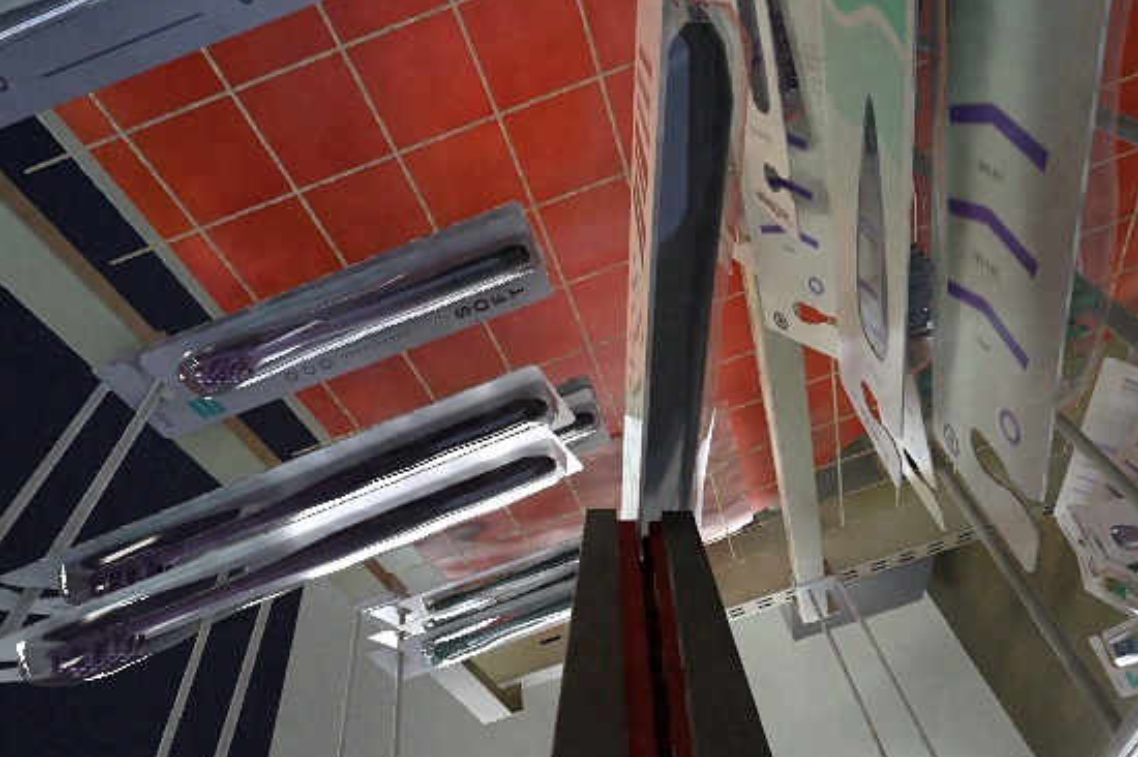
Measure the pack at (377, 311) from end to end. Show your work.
Real span ~ 20.9 cm
Endpoints: (169, 390), (537, 252)
Span in pixels = sqrt((537 - 169)**2 + (390 - 252)**2) = 393 px
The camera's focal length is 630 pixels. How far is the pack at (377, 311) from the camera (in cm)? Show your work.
Distance from the camera = focal length * real span / span in pixels = 630 * 20.9 / 393 = 33.5 cm
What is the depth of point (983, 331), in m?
0.139
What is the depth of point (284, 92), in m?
0.378
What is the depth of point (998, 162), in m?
0.115
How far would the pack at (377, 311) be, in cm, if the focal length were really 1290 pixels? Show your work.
Distance from the camera = focal length * real span / span in pixels = 1290 * 20.9 / 393 = 68.6 cm
